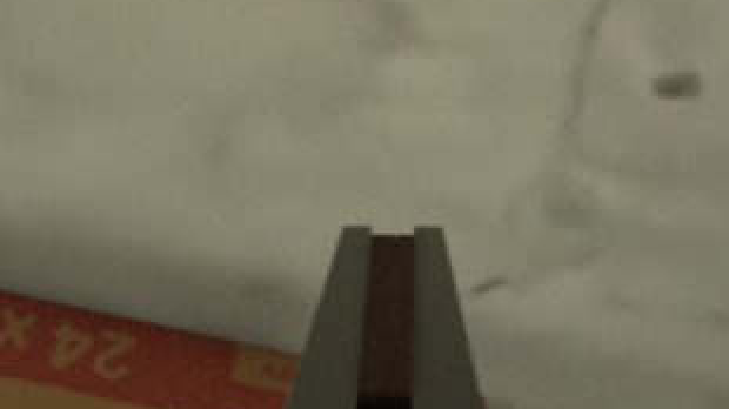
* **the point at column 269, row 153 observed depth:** 59 cm.
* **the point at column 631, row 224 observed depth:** 60 cm.
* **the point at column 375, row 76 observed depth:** 57 cm.
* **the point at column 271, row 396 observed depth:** 62 cm.
